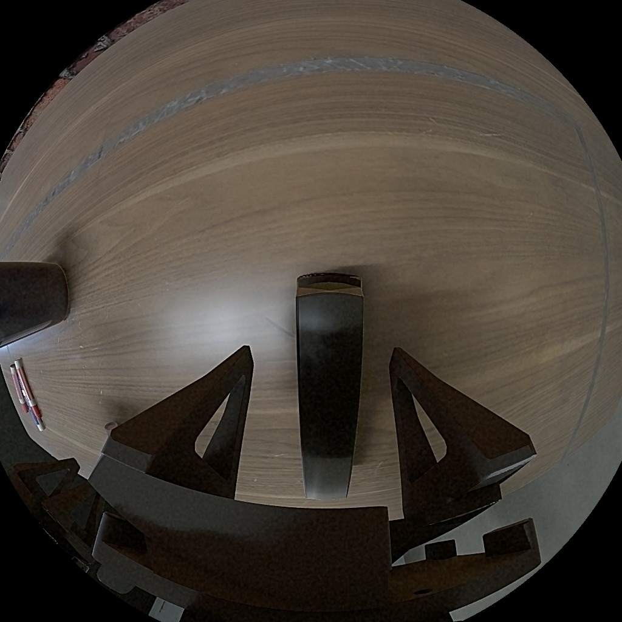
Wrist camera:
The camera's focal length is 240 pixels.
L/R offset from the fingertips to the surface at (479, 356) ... Right by 12.0 cm
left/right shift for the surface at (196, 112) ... Left by 9.8 cm
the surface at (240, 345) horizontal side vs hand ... Left
